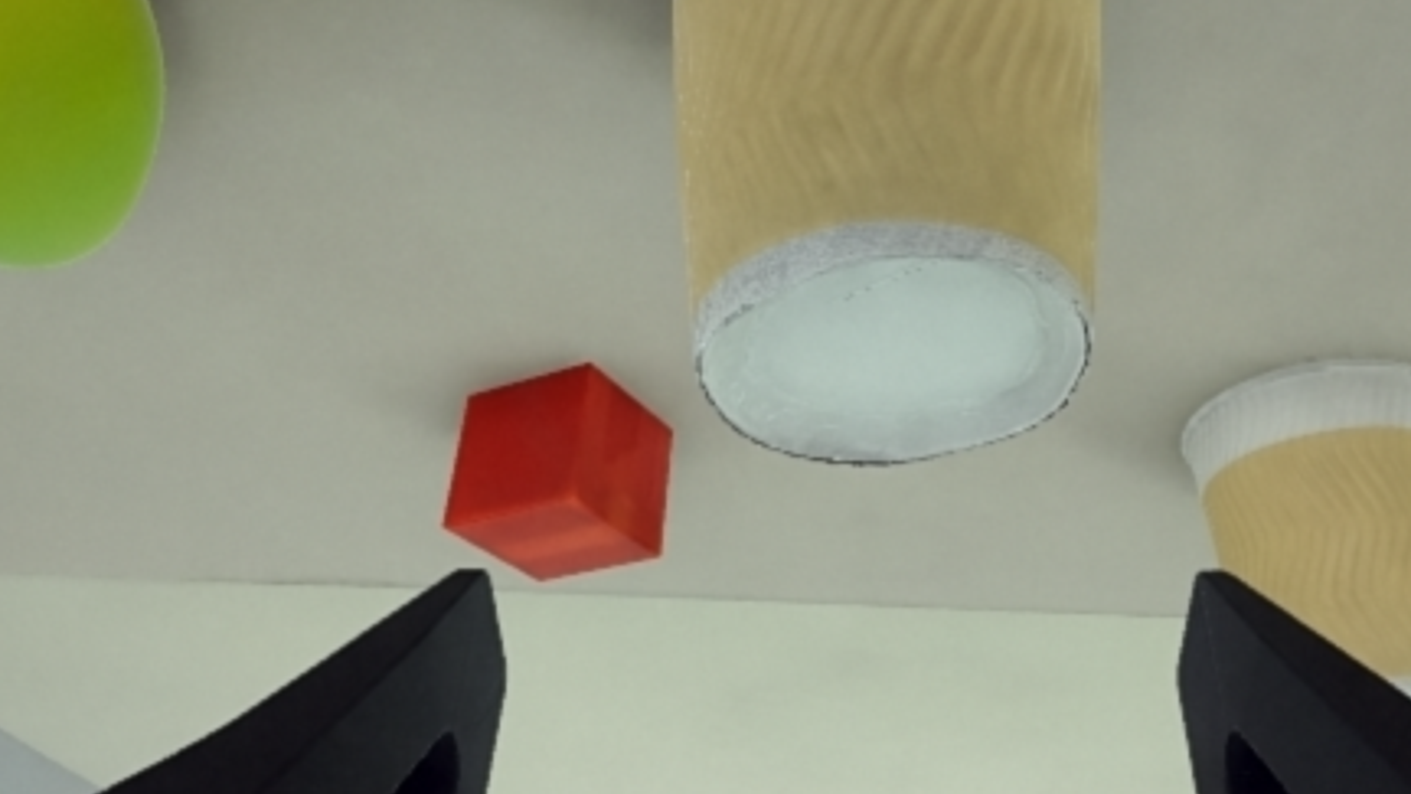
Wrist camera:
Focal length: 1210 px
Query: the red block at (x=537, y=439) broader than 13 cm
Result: no
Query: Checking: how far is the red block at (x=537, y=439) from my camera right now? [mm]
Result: 300
